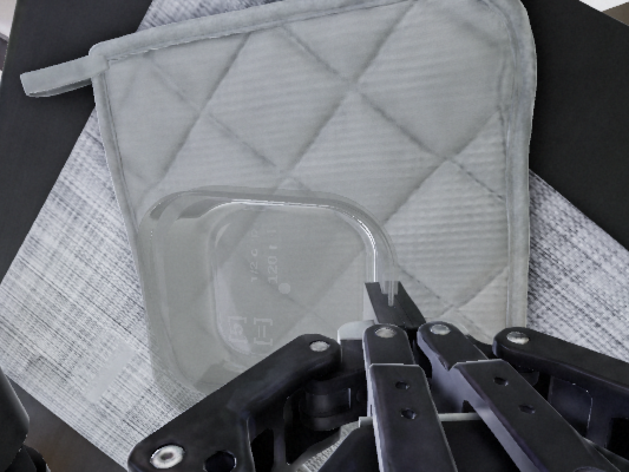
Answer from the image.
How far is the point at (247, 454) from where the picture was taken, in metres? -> Its depth is about 0.08 metres.
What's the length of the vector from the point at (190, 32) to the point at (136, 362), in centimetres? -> About 21 centimetres, straight-line.
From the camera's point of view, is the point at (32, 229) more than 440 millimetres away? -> no
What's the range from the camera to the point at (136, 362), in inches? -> Depth: 12 inches.
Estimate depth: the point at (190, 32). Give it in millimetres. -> Looks like 220 millimetres.
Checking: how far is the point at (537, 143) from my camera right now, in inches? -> That's 9 inches.
